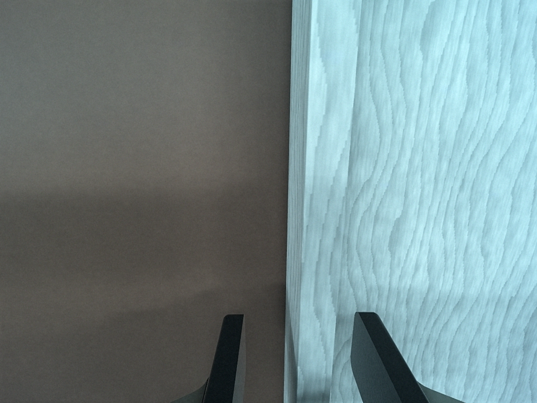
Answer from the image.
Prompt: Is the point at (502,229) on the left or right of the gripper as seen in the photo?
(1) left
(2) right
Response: 2

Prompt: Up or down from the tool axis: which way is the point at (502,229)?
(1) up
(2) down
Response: 1

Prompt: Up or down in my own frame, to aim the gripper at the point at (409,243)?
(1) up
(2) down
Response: 1

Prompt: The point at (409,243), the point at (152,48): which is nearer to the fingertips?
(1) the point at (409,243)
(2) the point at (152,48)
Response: 1

